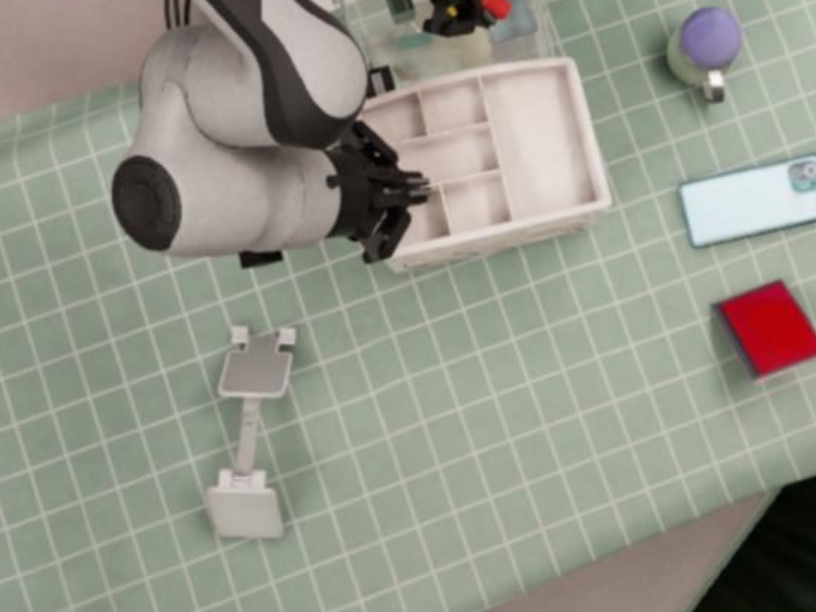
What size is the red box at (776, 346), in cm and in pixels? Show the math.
Physical span ≈ 13.1 cm
Opposite edges: (753, 287), (799, 404)
Span in pixels = √((799 − 753)² + (404 − 287)²) = 126 px
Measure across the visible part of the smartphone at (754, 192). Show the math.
Physical span ≈ 7.3 cm
Opposite edges: (749, 167), (764, 233)
Span in pixels = √((764 − 749)² + (233 − 167)²) = 68 px
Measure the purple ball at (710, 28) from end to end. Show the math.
Physical span ≈ 6.3 cm
Opposite edges: (710, 6), (710, 67)
Span in pixels = 67 − 6 = 61 px
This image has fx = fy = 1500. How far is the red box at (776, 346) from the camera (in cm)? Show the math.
Depth = focal length × physical span ÷ span in pixels = 1500 × 13.1 ÷ 126 = 156.0 cm
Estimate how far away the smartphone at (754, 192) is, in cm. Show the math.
Depth = focal length × physical span ÷ span in pixels = 1500 × 7.3 ÷ 68 = 161.0 cm
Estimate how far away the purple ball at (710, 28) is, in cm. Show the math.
Depth = focal length × physical span ÷ span in pixels = 1500 × 6.3 ÷ 61 = 154.9 cm
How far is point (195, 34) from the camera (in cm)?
112.9
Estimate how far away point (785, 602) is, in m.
1.830
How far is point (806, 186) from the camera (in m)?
1.622
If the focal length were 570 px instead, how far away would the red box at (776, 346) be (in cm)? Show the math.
Depth = focal length × physical span ÷ span in pixels = 570 × 13.1 ÷ 126 = 59.3 cm
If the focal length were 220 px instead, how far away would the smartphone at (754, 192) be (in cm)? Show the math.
Depth = focal length × physical span ÷ span in pixels = 220 × 7.3 ÷ 68 = 23.6 cm
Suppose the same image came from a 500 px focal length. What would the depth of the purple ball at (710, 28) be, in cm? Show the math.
Depth = focal length × physical span ÷ span in pixels = 500 × 6.3 ÷ 61 = 51.6 cm
